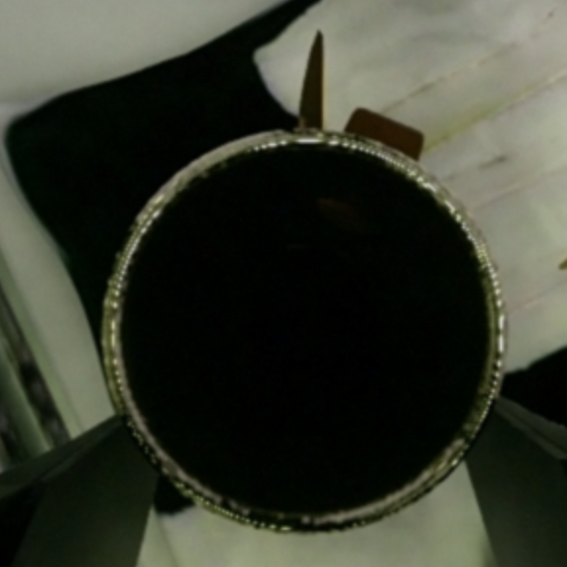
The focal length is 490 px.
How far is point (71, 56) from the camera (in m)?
0.188
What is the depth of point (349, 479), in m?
0.109
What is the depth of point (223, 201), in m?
0.114
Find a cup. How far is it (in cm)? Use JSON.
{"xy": [182, 260], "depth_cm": 12.0}
